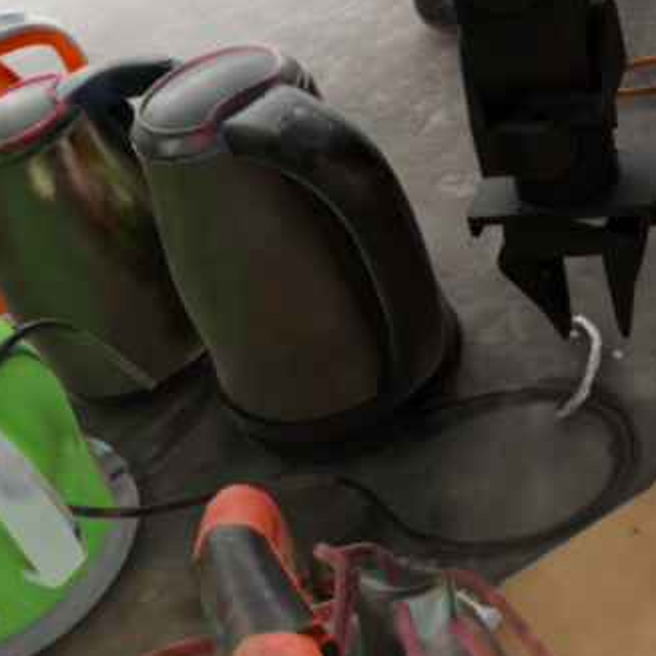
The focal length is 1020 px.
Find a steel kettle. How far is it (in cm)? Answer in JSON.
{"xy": [265, 235], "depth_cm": 53.6}
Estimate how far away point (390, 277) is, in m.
0.495
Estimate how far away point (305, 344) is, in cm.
57.0
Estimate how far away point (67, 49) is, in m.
0.819
